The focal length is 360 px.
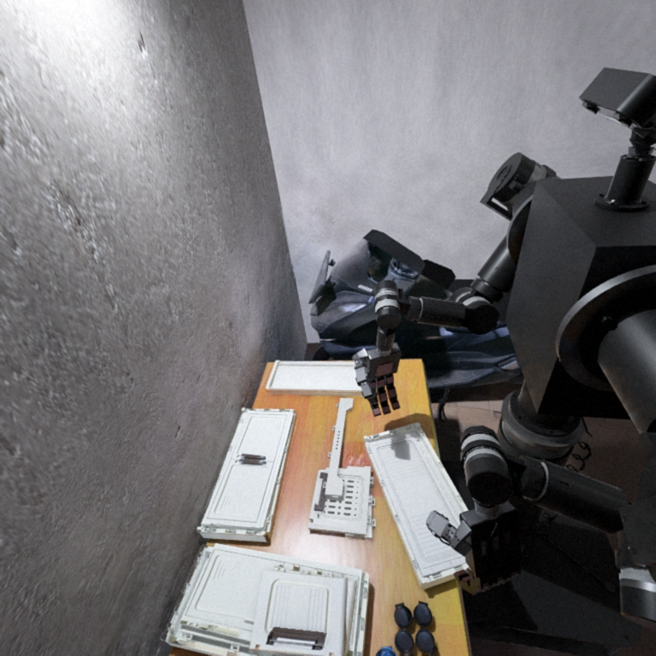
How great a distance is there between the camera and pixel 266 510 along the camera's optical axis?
1.135 m

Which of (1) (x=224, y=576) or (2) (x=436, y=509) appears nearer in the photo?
(1) (x=224, y=576)

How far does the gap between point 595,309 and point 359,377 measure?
71.3 cm

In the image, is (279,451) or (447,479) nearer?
(447,479)

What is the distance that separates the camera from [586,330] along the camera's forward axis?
50.5 cm

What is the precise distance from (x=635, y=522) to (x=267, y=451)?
3.615 ft

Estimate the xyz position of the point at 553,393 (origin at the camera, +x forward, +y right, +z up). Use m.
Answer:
(0.643, 0.399, -0.116)

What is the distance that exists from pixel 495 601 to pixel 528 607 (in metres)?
0.090

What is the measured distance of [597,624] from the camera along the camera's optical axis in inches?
40.99

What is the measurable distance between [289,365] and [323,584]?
0.937 metres

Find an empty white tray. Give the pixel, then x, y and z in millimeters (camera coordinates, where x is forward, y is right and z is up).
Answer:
[341,375], at (1637, 60, -214)

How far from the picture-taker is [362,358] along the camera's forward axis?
3.753ft

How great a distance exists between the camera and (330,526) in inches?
43.37

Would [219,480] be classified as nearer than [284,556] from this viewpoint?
No

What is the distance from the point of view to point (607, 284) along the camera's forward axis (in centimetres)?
47.5

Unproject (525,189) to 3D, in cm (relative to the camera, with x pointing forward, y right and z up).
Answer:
(88.2, 48.1, 33.7)

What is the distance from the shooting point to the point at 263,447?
4.338ft

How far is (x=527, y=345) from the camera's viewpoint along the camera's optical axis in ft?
2.425

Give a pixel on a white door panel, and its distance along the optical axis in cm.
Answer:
[244,476], 123.7 cm

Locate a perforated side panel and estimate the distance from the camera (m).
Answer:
(365, 478), 1.210 m
